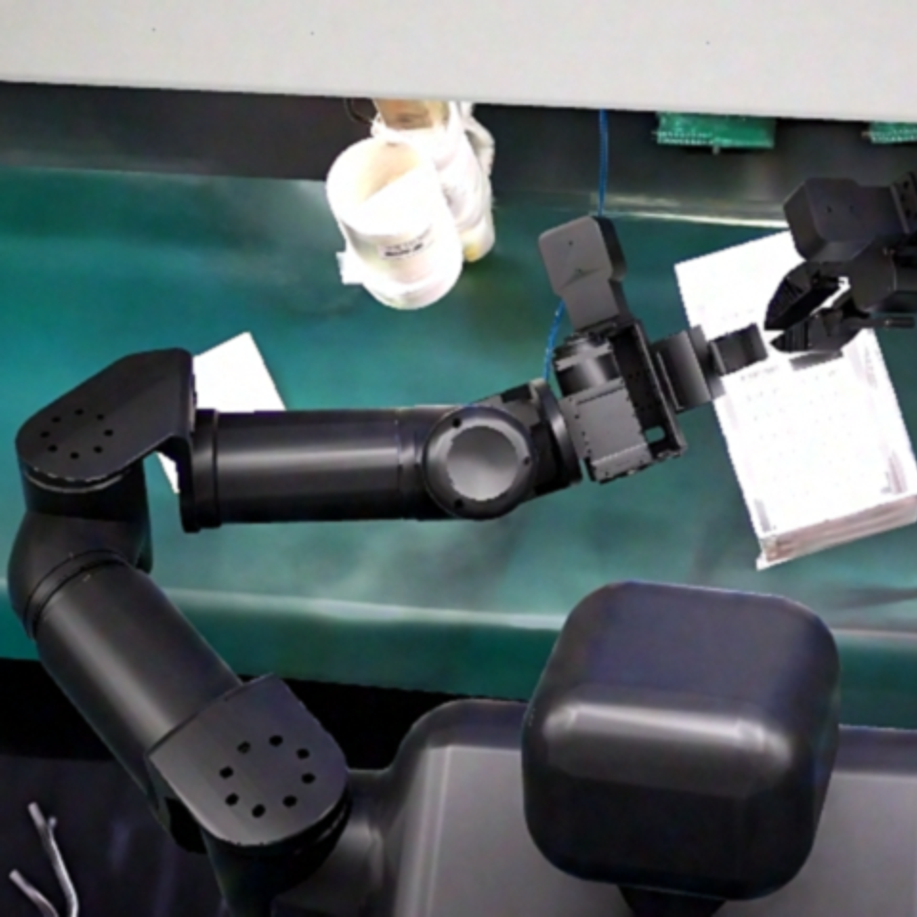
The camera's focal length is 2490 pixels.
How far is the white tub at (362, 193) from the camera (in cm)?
173.1
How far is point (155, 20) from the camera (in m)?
0.724
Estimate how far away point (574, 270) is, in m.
1.709
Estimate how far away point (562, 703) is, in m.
1.218
